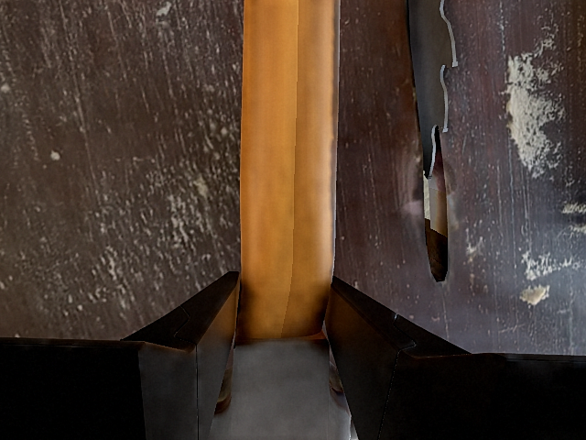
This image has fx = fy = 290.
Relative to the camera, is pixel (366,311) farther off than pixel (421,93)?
No.
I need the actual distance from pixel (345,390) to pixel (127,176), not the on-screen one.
Roughly 193 millimeters.
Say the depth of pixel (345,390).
Roughly 86 millimeters.
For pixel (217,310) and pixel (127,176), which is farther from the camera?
Pixel (127,176).
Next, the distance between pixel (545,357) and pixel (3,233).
Roughly 287 millimeters.
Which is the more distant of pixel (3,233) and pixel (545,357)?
Pixel (3,233).
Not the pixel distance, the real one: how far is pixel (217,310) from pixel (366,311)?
Roughly 40 millimeters.
